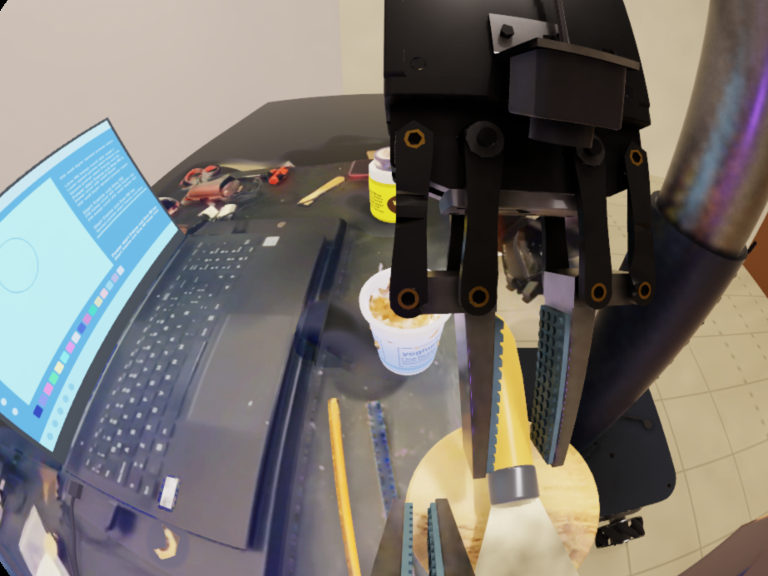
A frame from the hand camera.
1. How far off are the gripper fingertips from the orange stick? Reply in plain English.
The distance separating the orange stick from the fingertips is 12.3 cm.
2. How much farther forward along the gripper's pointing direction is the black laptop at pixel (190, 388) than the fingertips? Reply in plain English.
Depth-wise, along the approach, the black laptop at pixel (190, 388) lies in front of the fingers by 14.0 cm.
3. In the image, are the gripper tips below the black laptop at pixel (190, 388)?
Yes.
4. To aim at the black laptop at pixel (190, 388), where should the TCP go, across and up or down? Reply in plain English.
The planar move that aligns the end effector with the black laptop at pixel (190, 388) is 20.2 cm to the left and 1.5 cm up.
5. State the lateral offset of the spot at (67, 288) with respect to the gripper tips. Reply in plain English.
Taken left-right from the claw, the spot at (67, 288) is located 36.1 cm to the left.
